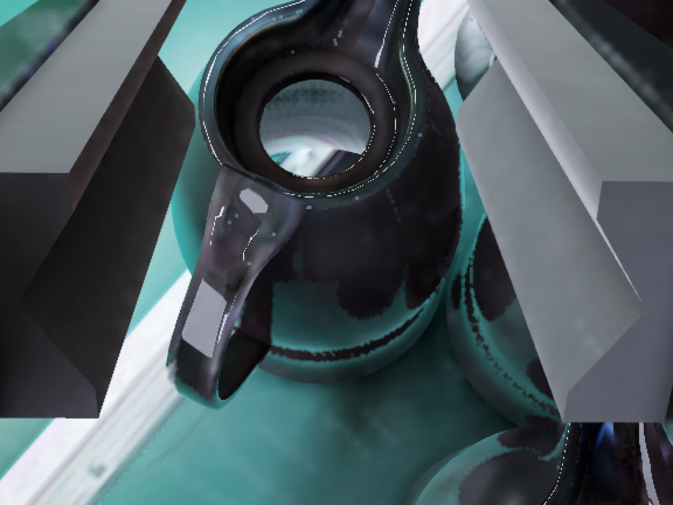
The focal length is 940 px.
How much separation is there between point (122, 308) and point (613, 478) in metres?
0.245

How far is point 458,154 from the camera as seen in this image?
13.74 inches

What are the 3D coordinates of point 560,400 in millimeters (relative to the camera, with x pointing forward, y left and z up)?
(70, -17, -11)

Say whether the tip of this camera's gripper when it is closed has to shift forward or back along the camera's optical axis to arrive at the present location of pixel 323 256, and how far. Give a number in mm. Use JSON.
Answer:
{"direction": "forward", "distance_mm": 202}

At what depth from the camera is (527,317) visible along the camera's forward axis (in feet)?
0.264

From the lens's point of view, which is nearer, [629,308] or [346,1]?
[629,308]

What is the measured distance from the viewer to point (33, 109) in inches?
2.74

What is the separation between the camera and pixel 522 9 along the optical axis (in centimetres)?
10.0

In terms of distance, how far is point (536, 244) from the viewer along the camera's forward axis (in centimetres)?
8.3

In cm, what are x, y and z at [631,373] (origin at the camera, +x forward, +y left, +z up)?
(6.7, -2.1, -0.9)

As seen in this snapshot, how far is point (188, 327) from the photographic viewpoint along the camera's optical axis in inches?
12.31

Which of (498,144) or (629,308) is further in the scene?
(498,144)

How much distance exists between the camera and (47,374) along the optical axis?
0.066 metres

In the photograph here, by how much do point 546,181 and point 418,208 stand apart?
237mm

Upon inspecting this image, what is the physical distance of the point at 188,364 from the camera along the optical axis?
321mm

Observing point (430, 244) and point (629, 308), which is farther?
point (430, 244)

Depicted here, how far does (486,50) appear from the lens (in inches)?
18.26

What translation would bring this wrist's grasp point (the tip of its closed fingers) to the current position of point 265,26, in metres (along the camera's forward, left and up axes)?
(0.202, 0.023, 0.052)

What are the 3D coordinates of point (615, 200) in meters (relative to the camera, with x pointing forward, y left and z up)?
(0.061, -0.018, 0.003)

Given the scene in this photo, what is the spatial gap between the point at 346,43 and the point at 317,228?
72mm

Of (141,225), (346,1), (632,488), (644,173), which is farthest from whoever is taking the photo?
(346,1)

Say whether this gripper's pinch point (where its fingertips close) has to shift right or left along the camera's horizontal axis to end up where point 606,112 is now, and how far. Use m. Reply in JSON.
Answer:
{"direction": "right", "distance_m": 0.022}

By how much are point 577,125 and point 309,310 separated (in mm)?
286

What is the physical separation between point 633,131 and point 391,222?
25.1cm

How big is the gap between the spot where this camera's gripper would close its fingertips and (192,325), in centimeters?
20.5

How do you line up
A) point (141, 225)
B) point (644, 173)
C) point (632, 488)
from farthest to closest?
point (632, 488) > point (141, 225) > point (644, 173)

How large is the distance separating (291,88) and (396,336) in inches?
4.97
